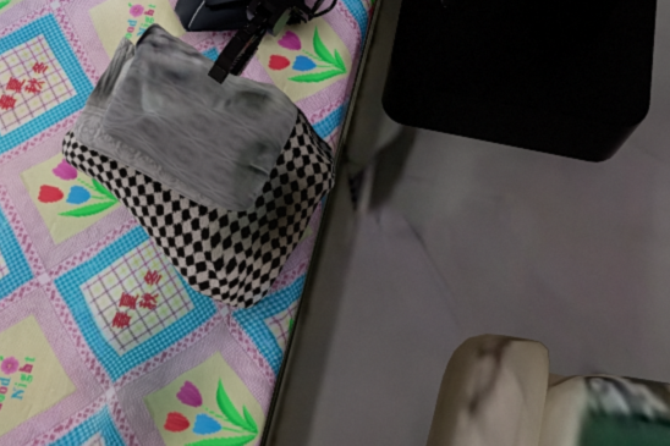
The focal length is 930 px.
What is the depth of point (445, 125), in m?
2.309
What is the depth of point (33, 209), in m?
1.636
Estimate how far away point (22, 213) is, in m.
1.633
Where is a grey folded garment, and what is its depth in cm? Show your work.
Position in the image: (202, 150)
Opposite edges: (101, 74), (275, 164)
Apparent size = sqrt((275 - 101)**2 + (164 - 74)**2) = 196 px
Real size ~ 31.9 cm
Distance from the camera = focal length * real size / apparent size = 930 * 31.9 / 196 = 151.4 cm
